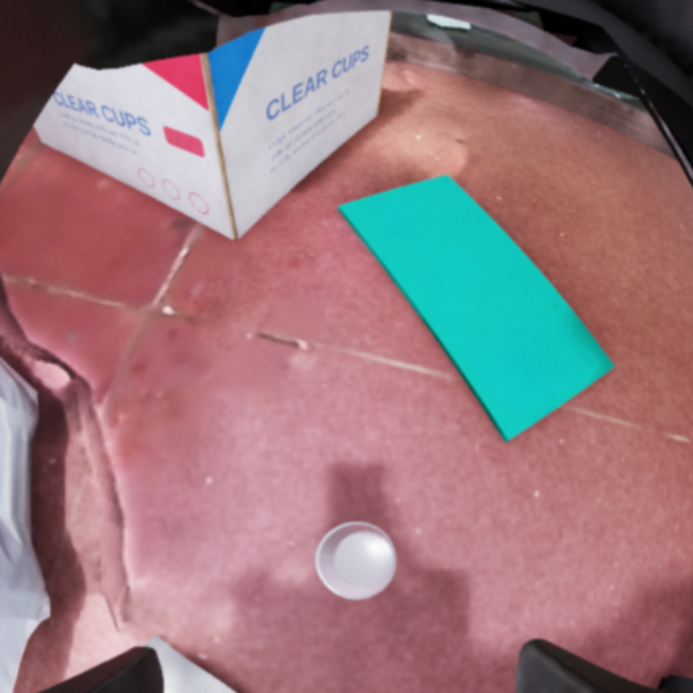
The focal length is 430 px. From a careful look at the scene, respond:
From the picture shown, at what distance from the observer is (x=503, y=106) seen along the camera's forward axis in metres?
0.51

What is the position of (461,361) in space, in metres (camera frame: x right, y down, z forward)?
(0.082, 0.010, 0.302)

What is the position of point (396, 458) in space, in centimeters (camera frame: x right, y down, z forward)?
(3.3, 7.2, 27.1)

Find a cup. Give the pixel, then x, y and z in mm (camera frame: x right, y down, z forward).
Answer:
(347, 551), at (1, 88, 172)

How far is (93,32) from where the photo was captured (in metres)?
0.02

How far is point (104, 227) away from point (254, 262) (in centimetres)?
15.6

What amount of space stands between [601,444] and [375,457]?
0.582 ft

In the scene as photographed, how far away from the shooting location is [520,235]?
37.9 cm

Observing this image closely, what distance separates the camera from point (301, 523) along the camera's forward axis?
24.7cm

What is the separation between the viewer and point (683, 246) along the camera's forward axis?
41.5 centimetres

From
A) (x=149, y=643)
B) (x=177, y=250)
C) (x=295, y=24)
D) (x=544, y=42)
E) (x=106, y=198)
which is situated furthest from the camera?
(x=106, y=198)

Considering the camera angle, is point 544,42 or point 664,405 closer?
point 544,42

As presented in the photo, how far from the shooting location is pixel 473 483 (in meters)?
0.27

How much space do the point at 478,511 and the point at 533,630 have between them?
93 mm

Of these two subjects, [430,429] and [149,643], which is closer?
[149,643]

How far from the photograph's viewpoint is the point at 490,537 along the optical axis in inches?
9.82

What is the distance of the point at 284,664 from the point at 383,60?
526 millimetres

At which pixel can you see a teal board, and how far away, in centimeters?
(433, 234), 35.9 centimeters

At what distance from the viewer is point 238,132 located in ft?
0.88
